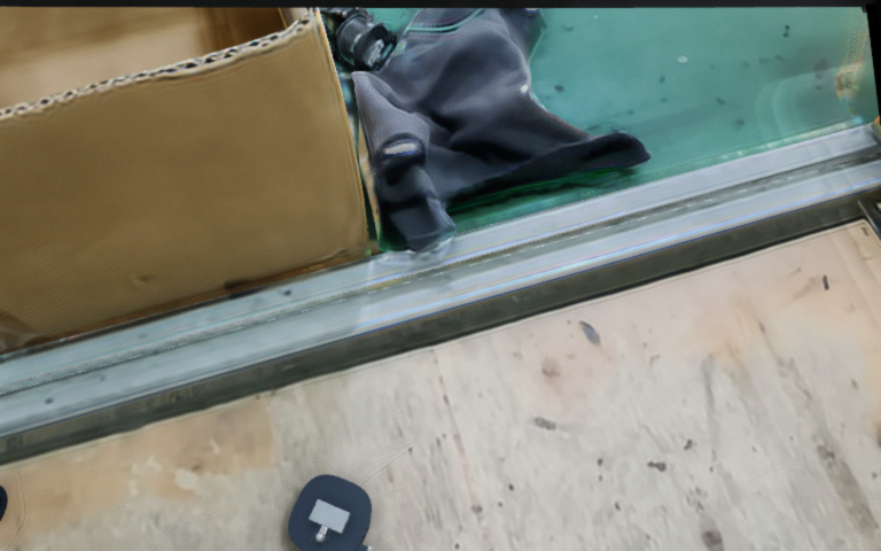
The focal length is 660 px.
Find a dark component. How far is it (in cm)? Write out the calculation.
Position in the image: (322, 510)
Endpoints: (291, 512), (371, 512)
Size in pixels = 371 - 291 = 80 px
True size ≈ 3.6 cm
Distance from the camera = focal length · true size / size in pixels = 660 · 3.6 / 80 = 29.7 cm
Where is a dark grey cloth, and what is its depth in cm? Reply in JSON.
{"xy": [449, 79], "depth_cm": 40.9}
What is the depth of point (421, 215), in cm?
35.3
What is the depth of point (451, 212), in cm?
40.6
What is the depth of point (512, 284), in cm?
35.8
